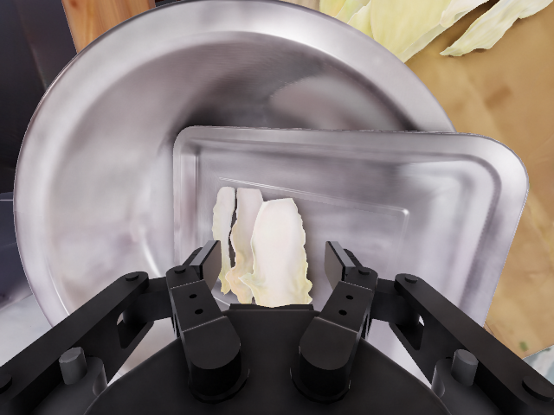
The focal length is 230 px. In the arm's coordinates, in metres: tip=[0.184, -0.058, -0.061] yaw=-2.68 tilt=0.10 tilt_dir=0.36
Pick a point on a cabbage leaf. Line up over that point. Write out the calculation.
Cabbage leaf: at (270, 253)
Spot straight below the gripper: (277, 235)
Offset right in the image ≈ -0.006 m
Offset up in the image ≈ -0.017 m
Image right, in the arm's axes = (cos(yaw), sin(yaw)) = (cos(-2.68), sin(-2.68)) = (-0.895, -0.445)
Image up, in the arm's axes = (-sin(yaw), cos(yaw)) = (0.445, -0.895)
Move = offset right × image right + offset up × image up = -0.006 × (-0.895, -0.445) + (-0.017) × (0.445, -0.895) = (-0.002, 0.018) m
New position = tip + move = (0.184, -0.058) + (-0.002, 0.018) = (0.182, -0.040) m
Distance to move = √((-0.002)² + 0.018²) = 0.018 m
Already lined up (within 0.02 m)? 0.018 < 0.02, so yes
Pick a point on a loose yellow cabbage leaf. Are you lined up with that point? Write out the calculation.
Loose yellow cabbage leaf: at (455, 4)
Spot straight below the gripper: (277, 235)
Offset right in the image ≈ 0.132 m
Offset up in the image ≈ 0.179 m
Image right, in the arm's axes = (cos(yaw), sin(yaw)) = (cos(-2.68), sin(-2.68)) = (-0.895, -0.445)
Image up, in the arm's axes = (-sin(yaw), cos(yaw)) = (0.445, -0.895)
Move = offset right × image right + offset up × image up = 0.132 × (-0.895, -0.445) + 0.179 × (0.445, -0.895) = (-0.038, -0.219) m
New position = tip + move = (0.184, -0.058) + (-0.038, -0.219) = (0.146, -0.277) m
Distance to move = √((-0.038)² + (-0.219)²) = 0.222 m
Lined up (within 0.02 m)? 0.222 ≥ 0.02, so no
